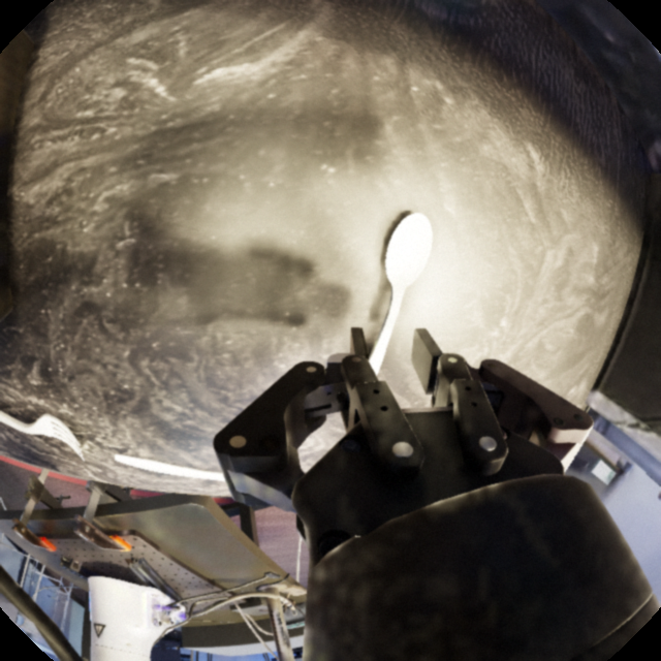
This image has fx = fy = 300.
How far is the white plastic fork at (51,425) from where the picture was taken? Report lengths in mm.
161
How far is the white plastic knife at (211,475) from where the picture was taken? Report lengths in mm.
224
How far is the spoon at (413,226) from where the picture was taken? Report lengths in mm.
184
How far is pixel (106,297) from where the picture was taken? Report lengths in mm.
150
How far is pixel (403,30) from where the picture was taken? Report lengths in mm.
127
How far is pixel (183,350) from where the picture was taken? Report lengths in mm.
179
